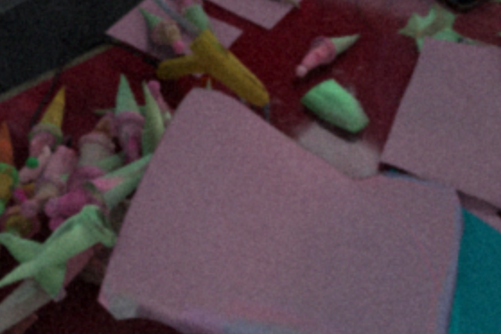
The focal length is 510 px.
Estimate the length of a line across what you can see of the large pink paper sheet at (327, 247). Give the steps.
Actual size ≈ 29.1 cm
Endpoints: (133, 195), (455, 281)
Size in the image = √((455 − 133)² + (281 − 195)²) = 333 px
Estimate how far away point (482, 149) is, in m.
0.53
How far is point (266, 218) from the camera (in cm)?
43.8
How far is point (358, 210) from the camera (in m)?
0.47
